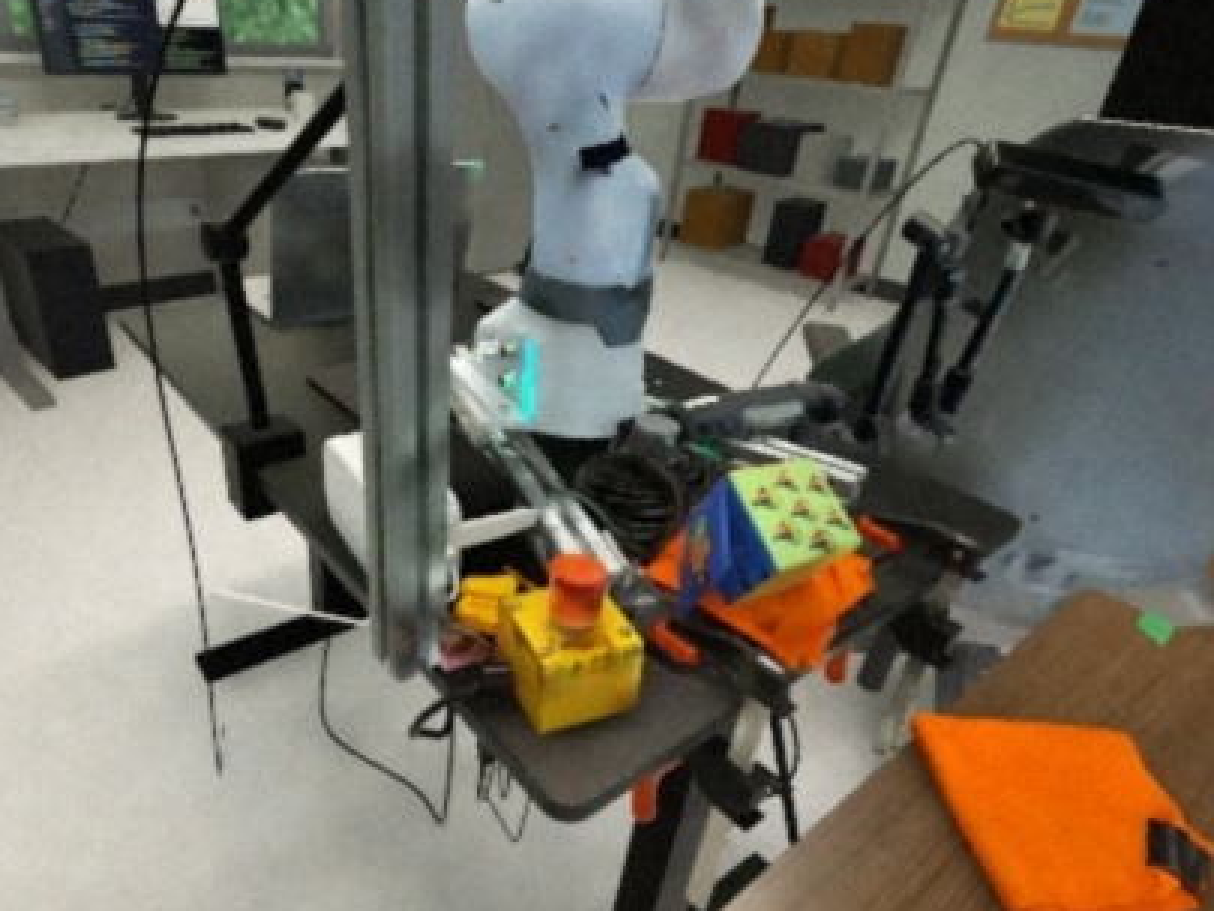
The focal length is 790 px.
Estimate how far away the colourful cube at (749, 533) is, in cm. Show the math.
Physical span ~ 11.5 cm
Edge pixels: (684, 555), (838, 504)
Span in the image = sqrt((838 - 684)**2 + (555 - 504)**2) = 162 px
Depth = focal length * physical span / span in the image = 790 * 11.5 / 162 = 56.1 cm
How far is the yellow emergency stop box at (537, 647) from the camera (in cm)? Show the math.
Physical span ~ 10.3 cm
Edge pixels: (477, 664), (629, 623)
Span in the image = sqrt((629 - 477)**2 + (664 - 623)**2) = 157 px
Depth = focal length * physical span / span in the image = 790 * 10.3 / 157 = 51.8 cm
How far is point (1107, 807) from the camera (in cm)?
50.3
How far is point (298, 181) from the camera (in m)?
0.98
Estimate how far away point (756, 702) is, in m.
0.53
